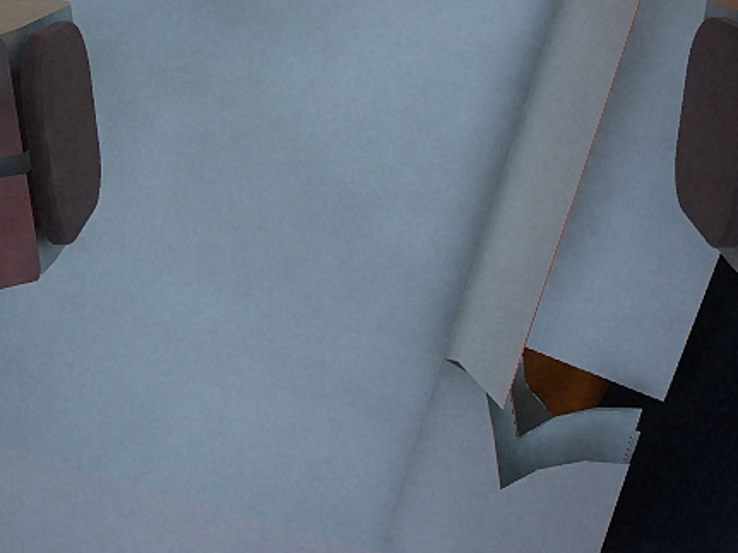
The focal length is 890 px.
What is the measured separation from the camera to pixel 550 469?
0.21 meters

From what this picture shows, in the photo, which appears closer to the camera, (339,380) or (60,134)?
(60,134)

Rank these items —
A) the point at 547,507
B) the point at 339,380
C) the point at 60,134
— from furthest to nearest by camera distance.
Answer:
1. the point at 339,380
2. the point at 547,507
3. the point at 60,134

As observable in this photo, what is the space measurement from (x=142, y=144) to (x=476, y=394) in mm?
102

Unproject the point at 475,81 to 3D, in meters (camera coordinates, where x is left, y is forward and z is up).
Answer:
(-0.026, 0.219, 0.048)

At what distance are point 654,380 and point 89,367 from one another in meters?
0.14

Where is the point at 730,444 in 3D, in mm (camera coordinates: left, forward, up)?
(-81, 204, -38)

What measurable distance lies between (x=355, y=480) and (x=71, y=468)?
0.241ft

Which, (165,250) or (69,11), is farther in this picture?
(165,250)

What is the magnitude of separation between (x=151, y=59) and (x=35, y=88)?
10.4 cm

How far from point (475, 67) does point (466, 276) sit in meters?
0.05

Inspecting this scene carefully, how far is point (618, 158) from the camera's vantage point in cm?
21.7

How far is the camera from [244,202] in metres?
0.22

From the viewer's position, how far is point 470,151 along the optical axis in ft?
0.73

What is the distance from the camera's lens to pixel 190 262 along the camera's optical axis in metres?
0.22

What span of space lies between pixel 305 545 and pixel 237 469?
0.089 feet

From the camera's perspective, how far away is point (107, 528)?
0.759 feet

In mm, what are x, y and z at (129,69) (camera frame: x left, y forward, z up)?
(58, 214, 50)

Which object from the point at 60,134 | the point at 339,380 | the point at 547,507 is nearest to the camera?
the point at 60,134

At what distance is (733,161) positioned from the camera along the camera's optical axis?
11.8 cm

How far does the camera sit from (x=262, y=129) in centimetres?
21.8

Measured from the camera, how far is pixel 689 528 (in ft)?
0.68

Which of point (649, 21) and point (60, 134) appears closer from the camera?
point (60, 134)
